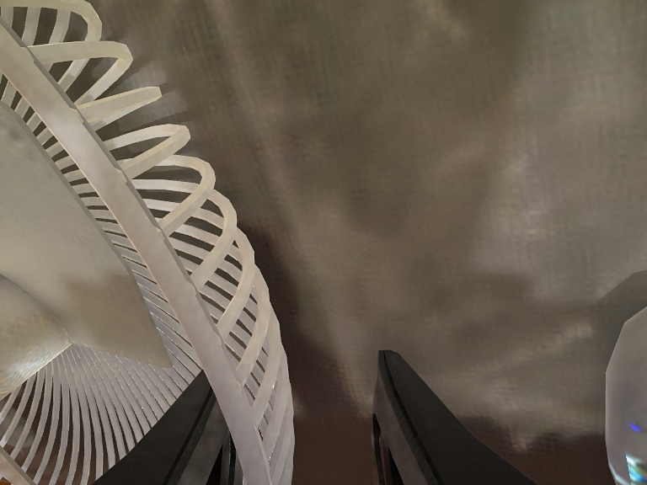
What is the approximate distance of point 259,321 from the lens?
0.256ft

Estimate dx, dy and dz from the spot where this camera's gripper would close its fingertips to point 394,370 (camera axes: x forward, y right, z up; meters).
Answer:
(-0.010, 0.018, 0.005)

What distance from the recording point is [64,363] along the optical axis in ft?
0.51

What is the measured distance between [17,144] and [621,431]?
0.342 ft

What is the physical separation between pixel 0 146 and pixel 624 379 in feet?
0.34

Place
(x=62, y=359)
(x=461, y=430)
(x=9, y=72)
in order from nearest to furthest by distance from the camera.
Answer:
(x=9, y=72), (x=461, y=430), (x=62, y=359)

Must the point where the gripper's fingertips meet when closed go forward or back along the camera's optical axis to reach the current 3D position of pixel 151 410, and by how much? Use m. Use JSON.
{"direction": "forward", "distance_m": 0.045}

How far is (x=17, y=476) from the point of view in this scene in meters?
0.13

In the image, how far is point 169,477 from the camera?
6.5 cm

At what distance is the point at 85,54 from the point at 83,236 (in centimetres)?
4.0

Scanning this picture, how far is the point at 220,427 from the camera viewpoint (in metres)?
0.09

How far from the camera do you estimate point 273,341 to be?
85 mm

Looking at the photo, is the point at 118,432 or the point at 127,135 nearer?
the point at 127,135

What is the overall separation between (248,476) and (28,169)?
0.06 meters

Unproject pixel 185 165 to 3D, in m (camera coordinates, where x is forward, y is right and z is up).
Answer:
(0.091, -0.025, 0.014)

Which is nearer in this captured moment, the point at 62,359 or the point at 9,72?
the point at 9,72

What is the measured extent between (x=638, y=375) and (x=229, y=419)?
6.0cm

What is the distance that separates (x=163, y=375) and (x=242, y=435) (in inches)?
3.13

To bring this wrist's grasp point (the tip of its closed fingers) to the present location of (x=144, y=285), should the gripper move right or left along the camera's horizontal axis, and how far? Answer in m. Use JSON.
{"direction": "left", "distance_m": 0.039}

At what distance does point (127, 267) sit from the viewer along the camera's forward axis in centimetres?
9.6

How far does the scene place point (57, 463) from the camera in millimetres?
175

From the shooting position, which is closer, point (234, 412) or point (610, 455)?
point (234, 412)

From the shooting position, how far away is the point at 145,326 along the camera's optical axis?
11.0 centimetres

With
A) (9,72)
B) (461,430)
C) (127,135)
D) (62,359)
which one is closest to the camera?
(9,72)

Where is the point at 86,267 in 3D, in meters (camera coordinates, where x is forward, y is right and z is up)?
(0.099, -0.046, -0.005)

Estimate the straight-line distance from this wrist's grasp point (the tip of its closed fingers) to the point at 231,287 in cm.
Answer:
2.4

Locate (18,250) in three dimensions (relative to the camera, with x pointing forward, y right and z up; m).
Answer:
(0.101, -0.060, -0.002)
